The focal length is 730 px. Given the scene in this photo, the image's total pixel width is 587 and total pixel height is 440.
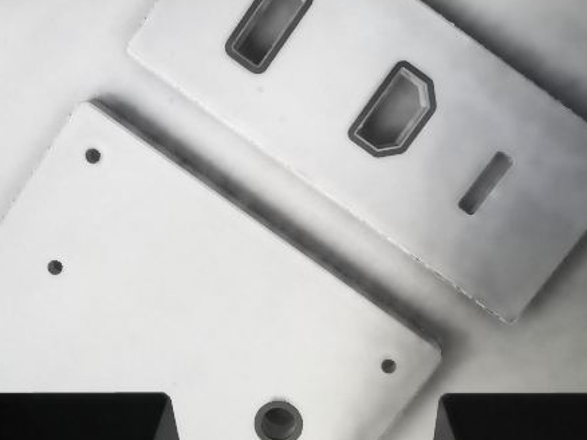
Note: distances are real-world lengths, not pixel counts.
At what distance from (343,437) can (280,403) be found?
18 millimetres

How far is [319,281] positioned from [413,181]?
1.32 inches

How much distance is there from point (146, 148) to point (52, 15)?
0.138 feet

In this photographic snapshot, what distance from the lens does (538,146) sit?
174 millimetres

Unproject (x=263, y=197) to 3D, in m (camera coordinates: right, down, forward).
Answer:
(-0.008, -0.006, 0.186)

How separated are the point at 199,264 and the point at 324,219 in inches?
1.34

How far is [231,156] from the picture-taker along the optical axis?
0.185 meters

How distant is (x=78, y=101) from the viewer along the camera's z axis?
0.183 metres

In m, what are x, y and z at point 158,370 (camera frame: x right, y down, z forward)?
(-0.034, 0.039, 0.186)

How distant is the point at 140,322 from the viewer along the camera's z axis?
184 mm

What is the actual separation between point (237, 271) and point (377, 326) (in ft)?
0.122

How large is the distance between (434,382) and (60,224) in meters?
0.105

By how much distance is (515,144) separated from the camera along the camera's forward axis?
0.572ft

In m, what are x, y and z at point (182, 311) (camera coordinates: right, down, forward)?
(-0.028, 0.023, 0.183)

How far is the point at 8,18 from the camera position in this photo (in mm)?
180

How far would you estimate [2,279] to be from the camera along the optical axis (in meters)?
0.183

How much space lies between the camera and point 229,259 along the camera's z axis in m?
0.181

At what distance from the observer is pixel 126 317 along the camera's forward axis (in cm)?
18.4
